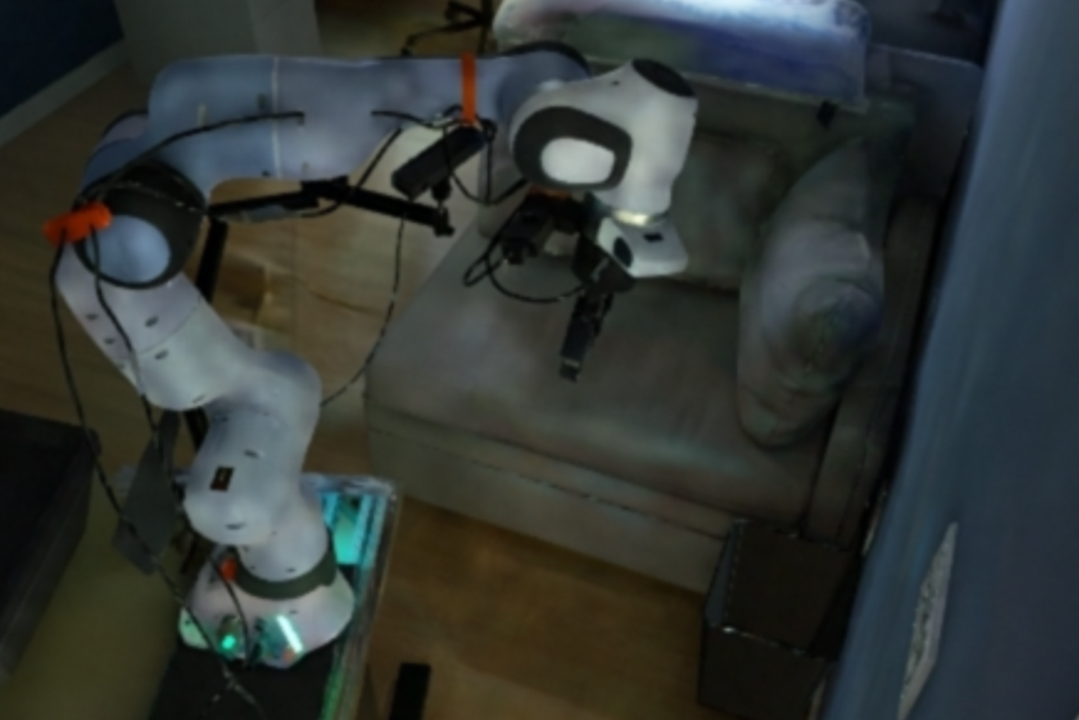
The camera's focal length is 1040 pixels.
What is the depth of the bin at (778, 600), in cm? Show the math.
Physical size ≈ 40.4 cm
Edges: (742, 719), (803, 536)
Size in the image = √((803 − 742)² + (719 − 536)²) = 193 px
Distance from the camera = focal length × physical size ÷ size in the image = 1040 × 40.4 ÷ 193 = 217.7 cm
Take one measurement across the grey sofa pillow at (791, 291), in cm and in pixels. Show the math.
Physical size ≈ 30.5 cm
Edges: (740, 291), (883, 291)
Size in the image = 883 − 740 = 143 px
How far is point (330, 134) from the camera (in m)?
0.92
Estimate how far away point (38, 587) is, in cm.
134.5
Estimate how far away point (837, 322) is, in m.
1.89
